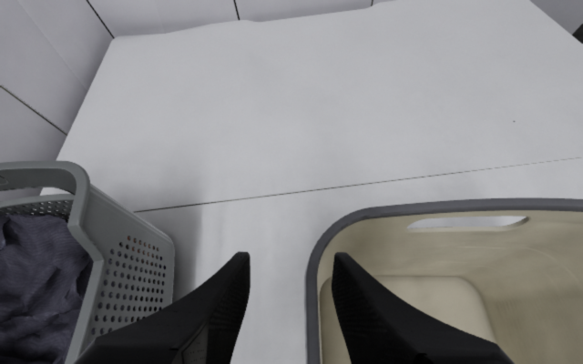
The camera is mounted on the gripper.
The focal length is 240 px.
### From the camera, how far is the grey plastic basket at [107, 231]?
Approximately 23.8 cm

### From the camera, how far is the surface at [189, 208]?
Approximately 41.5 cm

### From the camera, how far is the surface at [214, 229]?
Approximately 39.3 cm

### From the camera, how far is the surface at [379, 292]?
Approximately 8.0 cm

### From the camera, how far is the surface at [360, 187]?
Approximately 41.3 cm

### From the camera, how far is the surface at [41, 103]?
Approximately 50.1 cm

### Find the depth of the surface at [194, 20].
Approximately 69.0 cm

### Is the gap between the camera and the surface at [352, 205] smaller than 20 cm?
Nope

